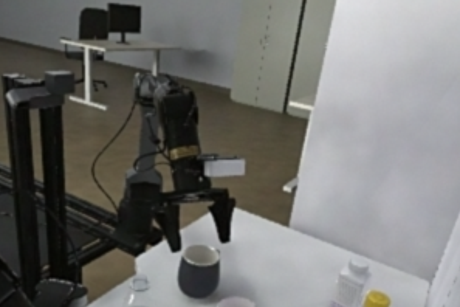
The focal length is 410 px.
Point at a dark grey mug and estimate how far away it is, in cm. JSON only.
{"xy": [194, 286], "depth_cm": 85.3}
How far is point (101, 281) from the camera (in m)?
2.080
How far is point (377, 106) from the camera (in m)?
1.035
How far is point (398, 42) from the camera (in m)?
0.967
